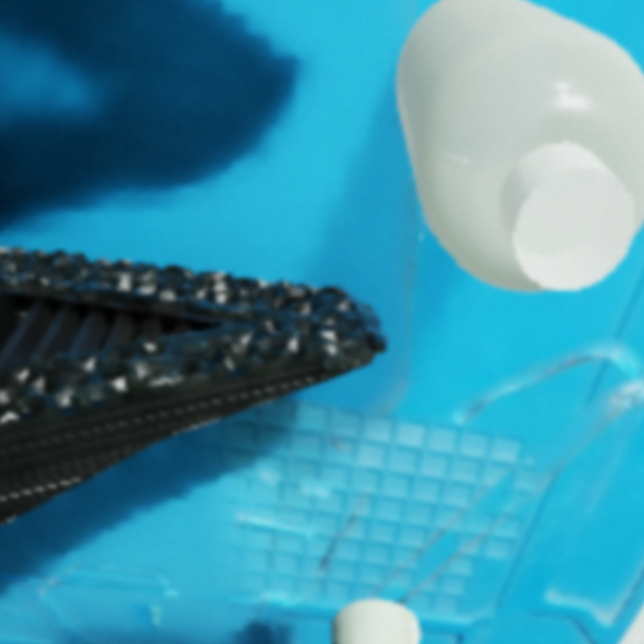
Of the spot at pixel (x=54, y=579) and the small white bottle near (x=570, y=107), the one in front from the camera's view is the small white bottle near (x=570, y=107).
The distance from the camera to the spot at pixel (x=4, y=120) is 14.4 centimetres.
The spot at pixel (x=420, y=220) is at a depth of 14.6 centimetres.
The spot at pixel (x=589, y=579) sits 18.1 centimetres from the camera.
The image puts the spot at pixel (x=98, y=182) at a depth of 14.7 centimetres.
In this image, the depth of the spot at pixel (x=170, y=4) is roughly 13.5 centimetres.
